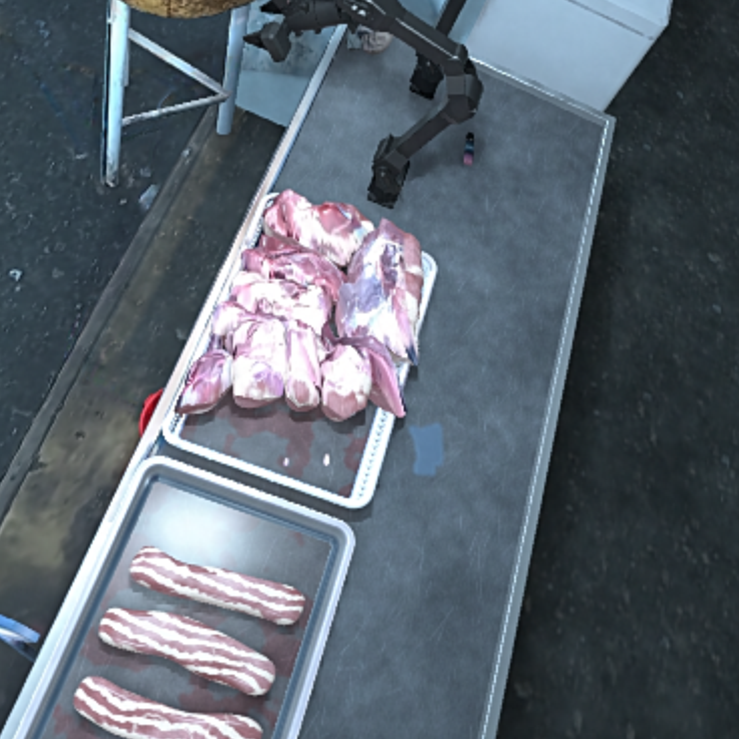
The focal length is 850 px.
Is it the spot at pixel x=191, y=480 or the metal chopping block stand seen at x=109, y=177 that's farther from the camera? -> The metal chopping block stand seen at x=109, y=177
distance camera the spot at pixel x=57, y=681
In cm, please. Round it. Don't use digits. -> One hundred thirty-three centimetres
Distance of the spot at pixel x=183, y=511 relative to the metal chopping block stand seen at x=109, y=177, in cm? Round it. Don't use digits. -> One hundred forty-eight centimetres
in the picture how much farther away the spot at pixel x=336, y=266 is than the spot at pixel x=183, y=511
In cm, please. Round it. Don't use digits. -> Twenty-six centimetres
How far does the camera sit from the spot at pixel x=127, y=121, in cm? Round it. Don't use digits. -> Two hundred forty-seven centimetres
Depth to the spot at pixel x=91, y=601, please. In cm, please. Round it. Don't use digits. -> One hundred thirty-eight centimetres
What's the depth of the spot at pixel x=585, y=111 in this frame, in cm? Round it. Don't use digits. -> Two hundred twenty centimetres
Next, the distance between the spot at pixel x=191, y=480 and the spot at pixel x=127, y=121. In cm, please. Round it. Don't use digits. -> One hundred thirty-nine centimetres
